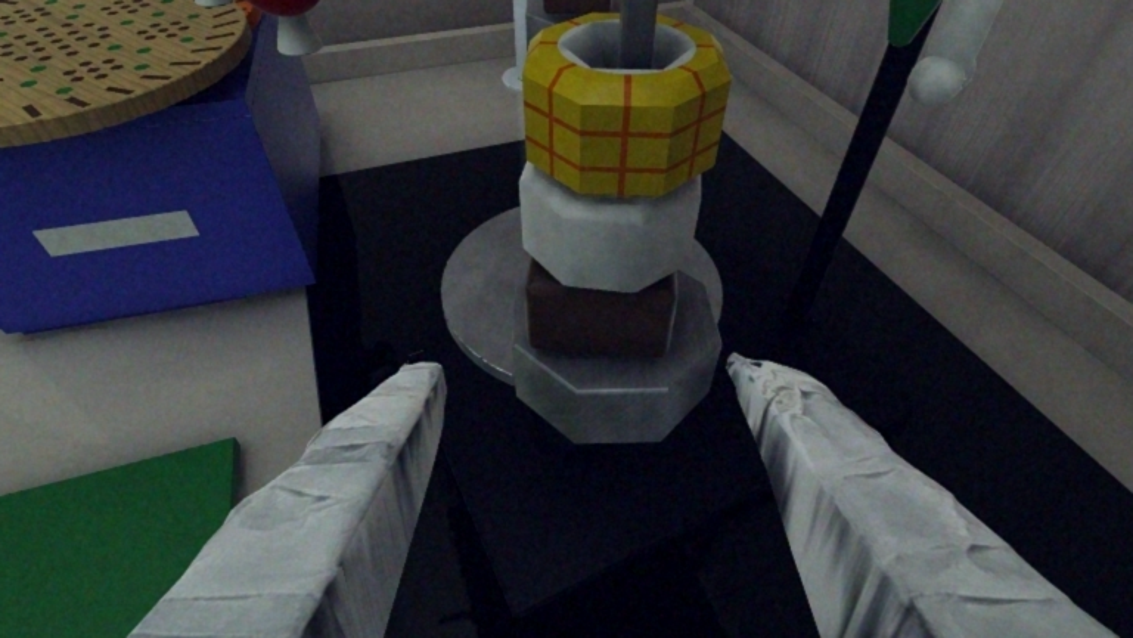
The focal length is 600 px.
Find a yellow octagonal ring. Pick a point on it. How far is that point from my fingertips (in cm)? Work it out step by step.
Where the fingertips would meet: pixel (590, 381), depth ≈ 10.3 cm
Yellow octagonal ring: pixel (669, 142), depth ≈ 7.7 cm
Ahead = object depth - fingertip depth = 7.7 - 10.3 = -2.6 cm
Right of the fingertips ≈ 0.9 cm
Down from the fingertips ≈ -3.4 cm
Distance = √(ahead² + right² + down²) = √((-2.6)² + 0.9² + (-3.4)²) = 4.4 cm
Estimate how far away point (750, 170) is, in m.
0.46
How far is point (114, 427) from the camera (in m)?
0.30
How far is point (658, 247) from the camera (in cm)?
9.1
